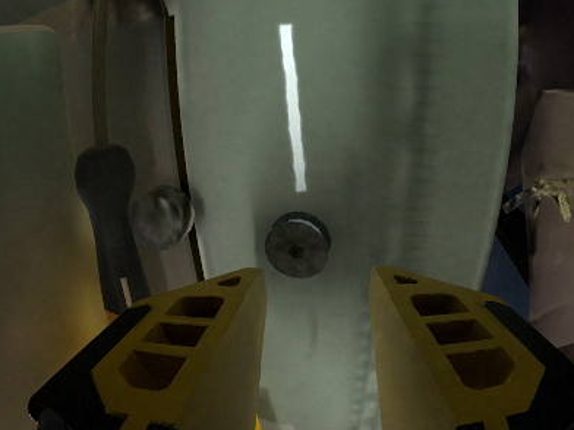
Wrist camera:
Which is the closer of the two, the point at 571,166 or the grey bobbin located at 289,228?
The grey bobbin located at 289,228 is closest.
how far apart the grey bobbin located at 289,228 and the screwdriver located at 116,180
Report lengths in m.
Best guess: 0.060 metres.
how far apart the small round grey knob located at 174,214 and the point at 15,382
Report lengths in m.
Looks like 0.088 metres.
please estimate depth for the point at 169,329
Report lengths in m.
It's about 0.066 metres away.
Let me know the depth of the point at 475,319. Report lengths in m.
Estimated at 0.059 metres.
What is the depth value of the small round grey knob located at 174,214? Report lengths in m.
The camera is 0.114 metres from the small round grey knob located at 174,214.
